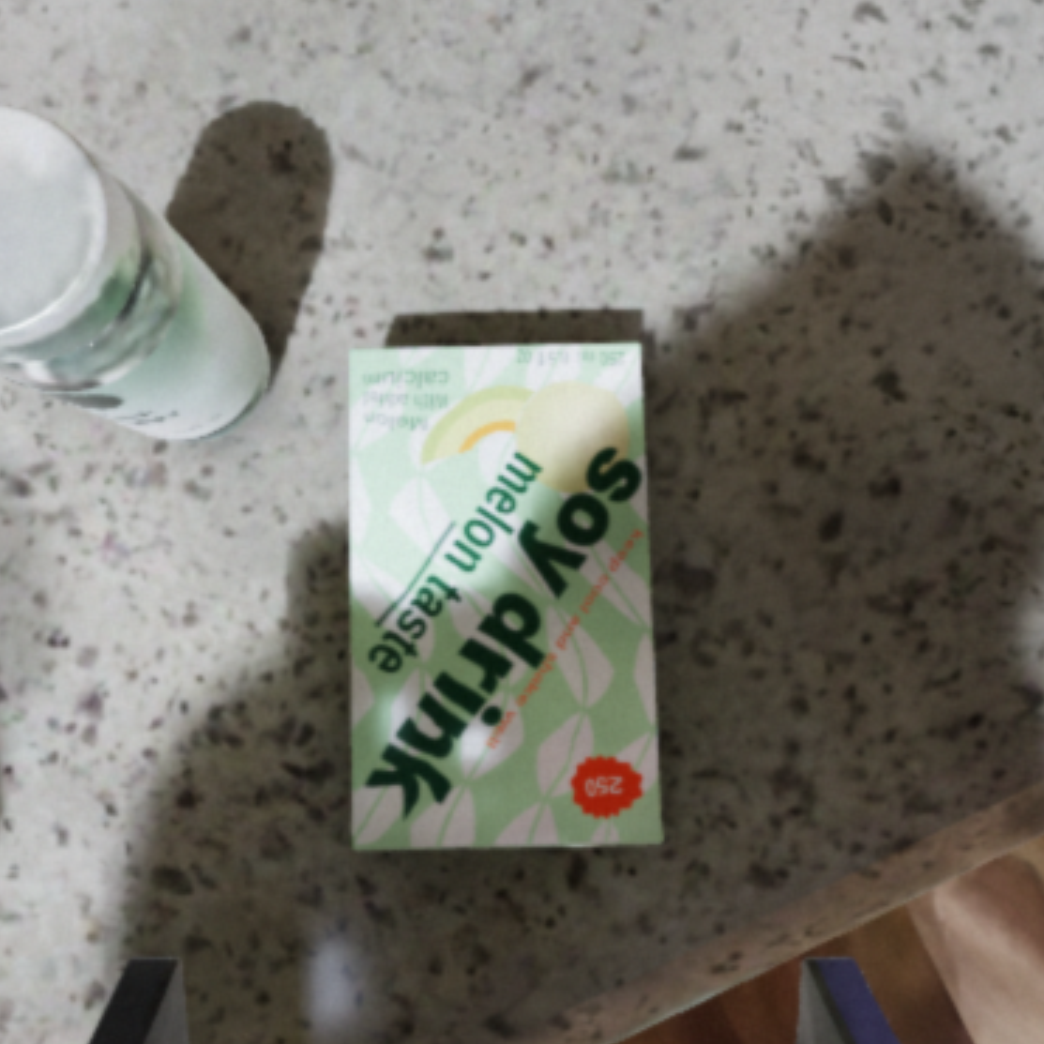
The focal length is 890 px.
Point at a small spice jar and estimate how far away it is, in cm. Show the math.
Pixel: (142, 381)
Endpoints: (84, 410), (201, 259)
Size in the image = √((201 − 84)² + (410 − 259)²) = 191 px
Real size ≈ 3.8 cm
Distance = focal length × real size / size in the image = 890 × 3.8 / 191 = 17.7 cm
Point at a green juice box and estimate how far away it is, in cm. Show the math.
Pixel: (530, 547)
Endpoints: (495, 346), (506, 846)
Size in the image = √((506 − 495)² + (846 − 346)²) = 500 px
Real size ≈ 10.8 cm
Distance = focal length × real size / size in the image = 890 × 10.8 / 500 = 19.2 cm
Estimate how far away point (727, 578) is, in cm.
23.2
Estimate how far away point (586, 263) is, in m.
0.241
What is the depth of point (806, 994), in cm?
12.1
